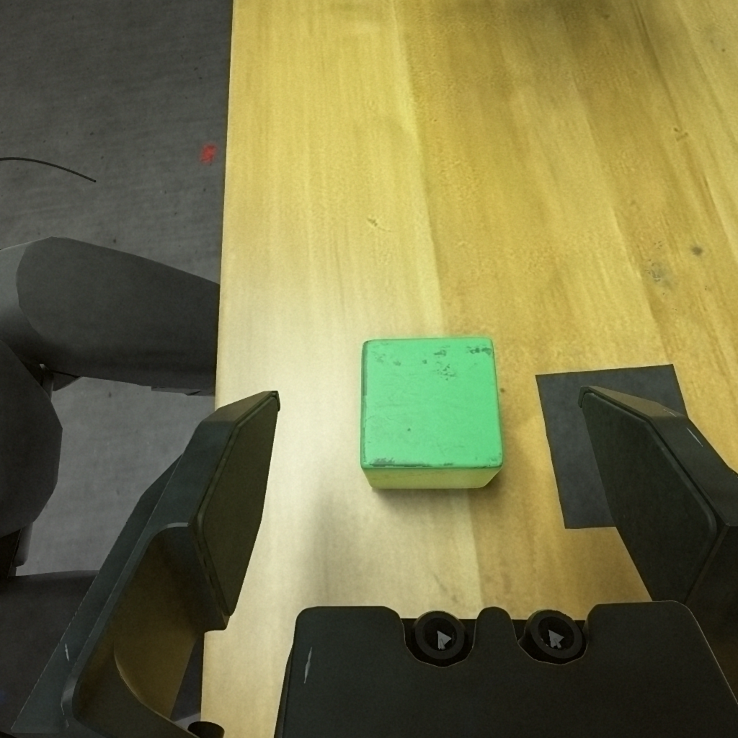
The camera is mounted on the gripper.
side shift to align with the green block: 0.6 centimeters right
the spot at pixel (599, 43) distance from fingertips: 23.2 centimeters
lateral correction for the spot at pixel (681, 101): 12.4 centimeters right
